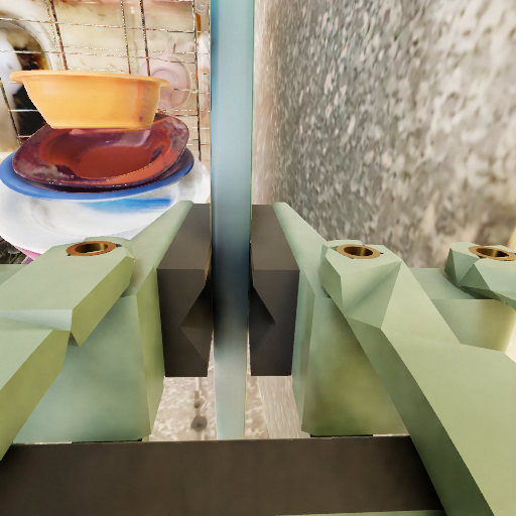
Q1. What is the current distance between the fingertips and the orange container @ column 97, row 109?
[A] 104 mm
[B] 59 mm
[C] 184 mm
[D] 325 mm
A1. D

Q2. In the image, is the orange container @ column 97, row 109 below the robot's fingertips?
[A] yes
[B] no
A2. B

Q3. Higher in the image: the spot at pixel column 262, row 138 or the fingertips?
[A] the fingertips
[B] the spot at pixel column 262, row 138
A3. B

